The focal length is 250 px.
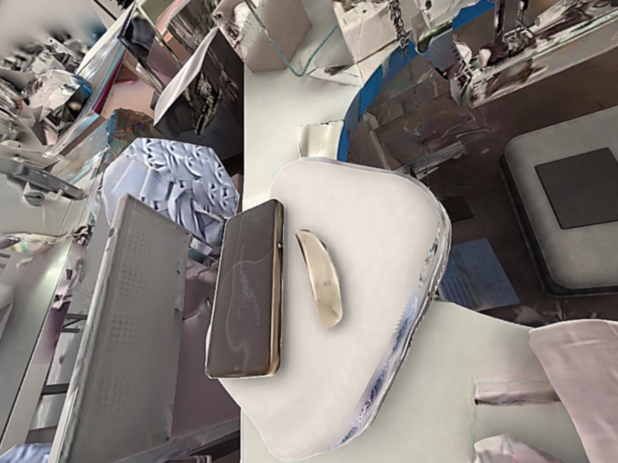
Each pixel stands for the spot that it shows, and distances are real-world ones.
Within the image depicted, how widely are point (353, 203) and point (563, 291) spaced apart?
0.769 m

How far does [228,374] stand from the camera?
202 millimetres

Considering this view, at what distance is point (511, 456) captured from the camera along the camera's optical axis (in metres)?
0.143

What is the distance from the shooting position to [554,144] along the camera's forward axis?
0.699 m

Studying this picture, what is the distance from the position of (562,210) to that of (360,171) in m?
0.708

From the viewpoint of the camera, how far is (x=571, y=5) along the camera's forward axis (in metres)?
0.223

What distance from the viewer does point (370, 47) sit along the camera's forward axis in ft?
1.339

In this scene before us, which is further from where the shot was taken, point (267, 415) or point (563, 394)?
point (267, 415)

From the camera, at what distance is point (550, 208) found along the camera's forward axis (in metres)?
0.648

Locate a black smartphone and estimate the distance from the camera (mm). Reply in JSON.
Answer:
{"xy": [260, 227], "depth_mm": 255}

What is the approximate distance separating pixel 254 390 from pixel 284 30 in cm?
60.9

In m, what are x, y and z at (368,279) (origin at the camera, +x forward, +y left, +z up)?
(0.195, -0.047, -0.038)

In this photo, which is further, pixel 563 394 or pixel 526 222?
pixel 526 222

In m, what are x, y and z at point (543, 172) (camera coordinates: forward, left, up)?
(0.680, -0.643, 0.158)

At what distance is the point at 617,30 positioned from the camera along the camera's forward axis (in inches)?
8.78

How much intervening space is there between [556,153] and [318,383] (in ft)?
2.976

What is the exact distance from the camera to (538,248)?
0.697 m

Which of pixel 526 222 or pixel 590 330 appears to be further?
pixel 526 222
